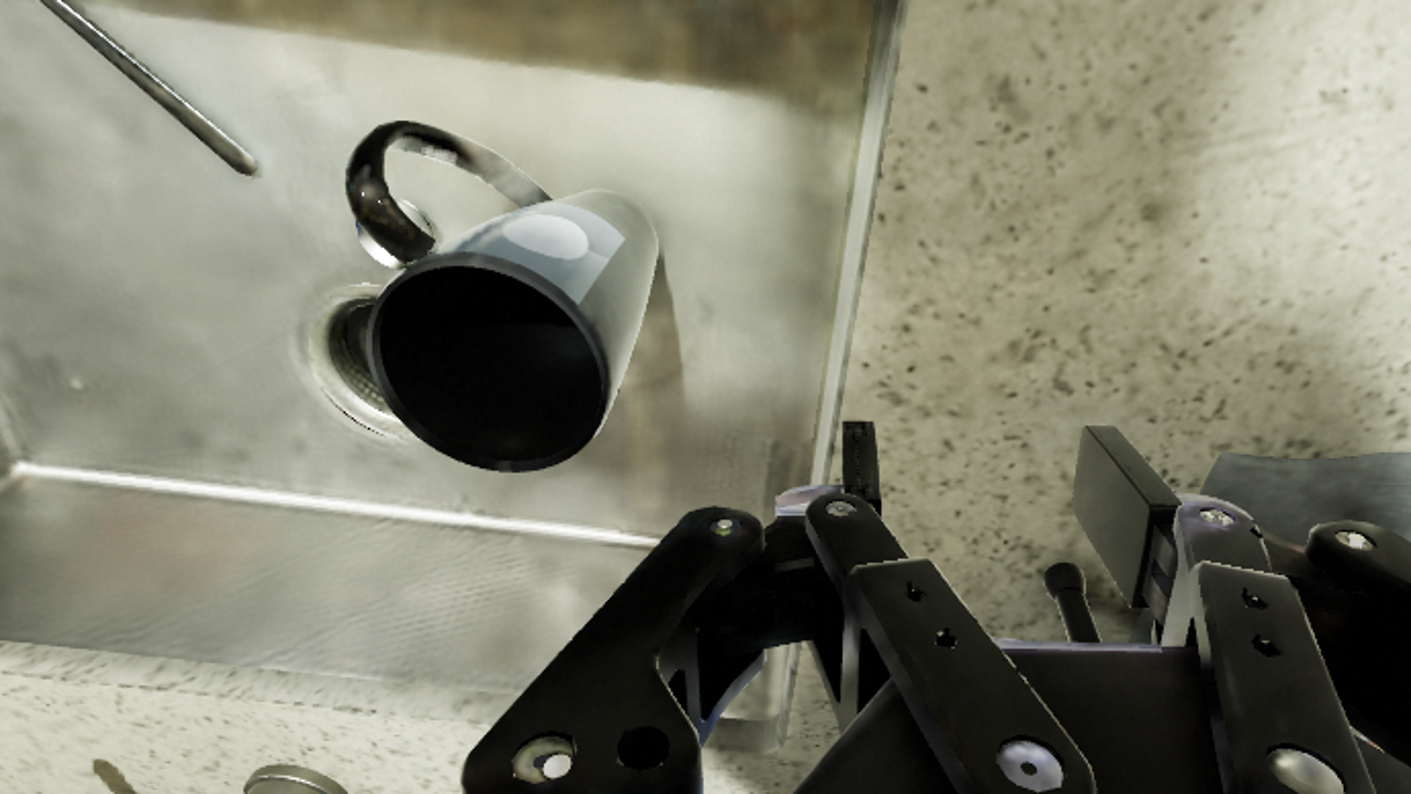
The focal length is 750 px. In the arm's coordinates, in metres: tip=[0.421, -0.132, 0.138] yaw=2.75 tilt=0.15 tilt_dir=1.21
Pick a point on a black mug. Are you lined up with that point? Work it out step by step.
Black mug: pixel (499, 312)
Spot straight below the gripper: (927, 293)
Offset right in the image ≈ -0.186 m
Offset up in the image ≈ -0.043 m
Image right, in the arm's axes = (cos(yaw), sin(yaw)) = (cos(2.75), sin(2.75)) = (-0.924, 0.382)
Image up, in the arm's axes = (-sin(yaw), cos(yaw)) = (-0.382, -0.924)
Move = offset right * image right + offset up * image up = -0.186 * (-0.924, 0.382) + (-0.043) * (-0.382, -0.924) = (0.188, -0.031) m
Target = tip + move = (0.421, -0.132) + (0.188, -0.031) = (0.609, -0.163) m
Distance to move = sqrt(0.188^2 + (-0.031)^2) = 0.191 m
Lined up (within 0.02 m)? 0.191 >= 0.02, so no
